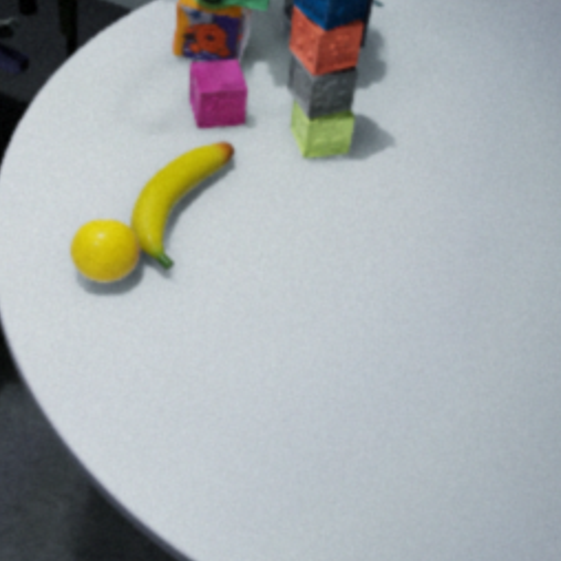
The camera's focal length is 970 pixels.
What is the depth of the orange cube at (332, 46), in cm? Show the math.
Actual span ≈ 7.3 cm
Edge pixels: (292, 38), (359, 52)
Apparent span = sqrt((359 - 292)^2 + (52 - 38)^2) = 68 px
Distance = focal length * actual span / apparent span = 970 * 7.3 / 68 = 104.1 cm
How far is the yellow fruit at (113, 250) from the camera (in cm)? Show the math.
Actual span ≈ 5.9 cm
Edge pixels: (71, 250), (138, 250)
Apparent span = 138 - 71 = 67 px
Distance = focal length * actual span / apparent span = 970 * 5.9 / 67 = 85.4 cm
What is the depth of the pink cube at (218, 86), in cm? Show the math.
Actual span ≈ 7.7 cm
Edge pixels: (218, 59), (218, 128)
Apparent span = 128 - 59 = 69 px
Distance = focal length * actual span / apparent span = 970 * 7.7 / 69 = 108.2 cm
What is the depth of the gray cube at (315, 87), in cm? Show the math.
Actual span ≈ 7.4 cm
Edge pixels: (287, 82), (353, 95)
Apparent span = sqrt((353 - 287)^2 + (95 - 82)^2) = 67 px
Distance = focal length * actual span / apparent span = 970 * 7.4 / 67 = 107.1 cm
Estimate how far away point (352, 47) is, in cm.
101.5
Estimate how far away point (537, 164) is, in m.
1.133
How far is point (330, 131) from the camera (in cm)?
106.2
